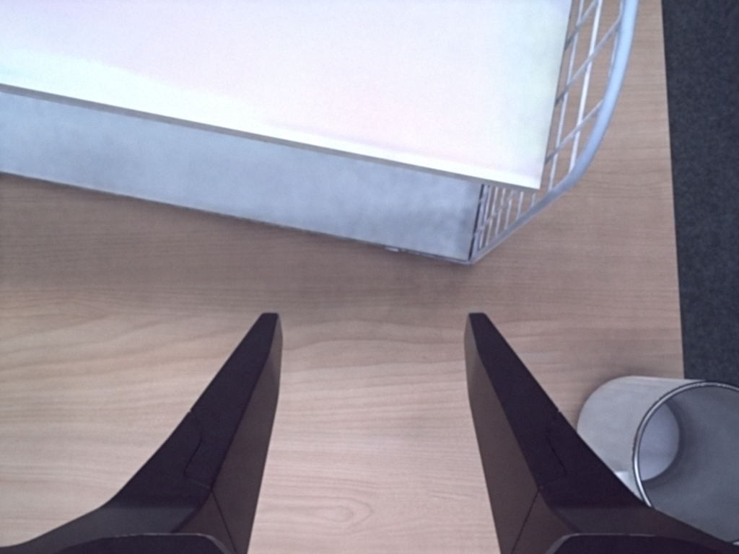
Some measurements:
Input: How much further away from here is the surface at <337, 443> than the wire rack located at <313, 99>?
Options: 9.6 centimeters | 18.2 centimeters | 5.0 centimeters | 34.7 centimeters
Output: 18.2 centimeters
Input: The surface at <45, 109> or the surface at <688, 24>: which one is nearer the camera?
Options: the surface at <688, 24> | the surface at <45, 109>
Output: the surface at <45, 109>
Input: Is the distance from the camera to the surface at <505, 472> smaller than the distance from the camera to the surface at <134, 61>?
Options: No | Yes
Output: Yes
